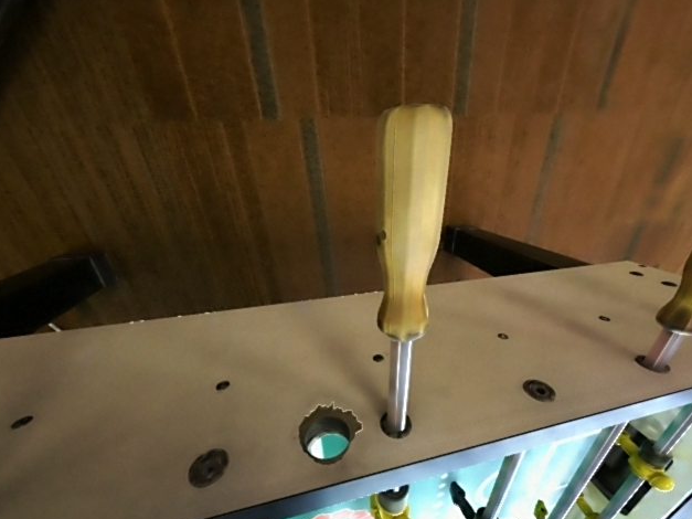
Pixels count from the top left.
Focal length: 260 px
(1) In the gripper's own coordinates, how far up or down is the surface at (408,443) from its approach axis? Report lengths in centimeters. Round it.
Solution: Down by 5 cm.
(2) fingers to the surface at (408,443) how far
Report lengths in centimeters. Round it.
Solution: Roughly 12 cm.
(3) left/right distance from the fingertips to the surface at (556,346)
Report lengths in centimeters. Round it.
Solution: Right by 23 cm.
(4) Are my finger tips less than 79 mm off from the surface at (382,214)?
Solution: No.
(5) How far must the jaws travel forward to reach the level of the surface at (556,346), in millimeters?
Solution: Roughly 216 mm.
